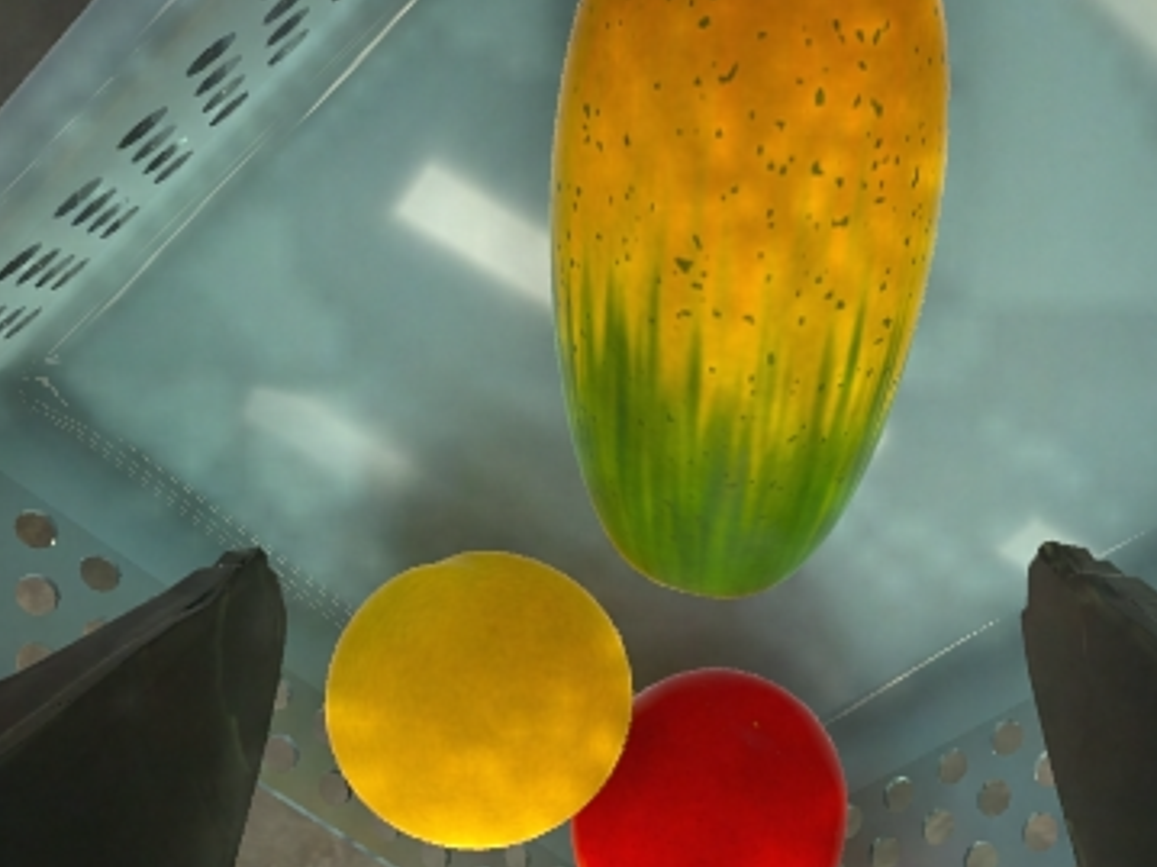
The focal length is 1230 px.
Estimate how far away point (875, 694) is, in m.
0.295
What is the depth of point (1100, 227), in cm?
22.5
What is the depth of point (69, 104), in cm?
13.8
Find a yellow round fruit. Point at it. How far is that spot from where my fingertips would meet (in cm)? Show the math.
Where the fingertips would meet: pixel (642, 541), depth ~ 14.0 cm
Yellow round fruit: pixel (475, 649), depth ~ 22.4 cm
Ahead = object depth - fingertip depth = 22.4 - 14.0 = 8.4 cm
Right of the fingertips ~ -3.4 cm
Down from the fingertips ~ 2.6 cm
Total distance = sqrt(ahead**2 + right**2 + down**2) = sqrt(8.4**2 + (-3.4)**2 + 2.6**2) = 9.4 cm
